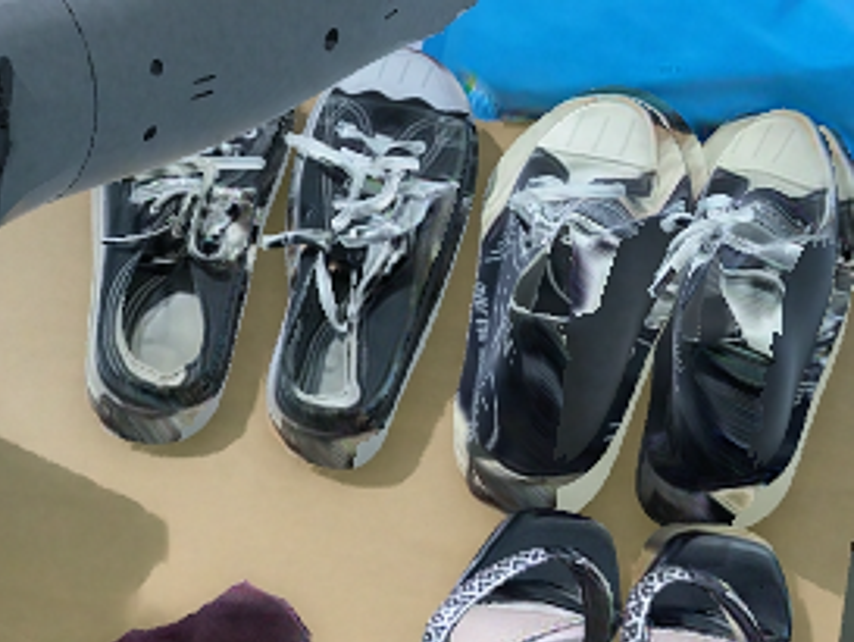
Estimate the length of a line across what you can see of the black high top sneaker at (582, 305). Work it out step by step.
Physical size ~ 10.1 cm
Opposite edges: (475, 277), (663, 326)
Apparent size = sqrt((663 - 475)**2 + (326 - 277)**2) = 194 px
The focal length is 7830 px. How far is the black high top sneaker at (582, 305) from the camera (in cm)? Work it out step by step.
Distance = focal length * physical size / apparent size = 7830 * 10.1 / 194 = 407.6 cm
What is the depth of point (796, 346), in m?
3.986
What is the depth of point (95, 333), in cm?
404.3
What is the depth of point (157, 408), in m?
4.012
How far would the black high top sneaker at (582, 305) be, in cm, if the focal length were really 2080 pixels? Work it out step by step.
Distance = focal length * physical size / apparent size = 2080 * 10.1 / 194 = 108.3 cm
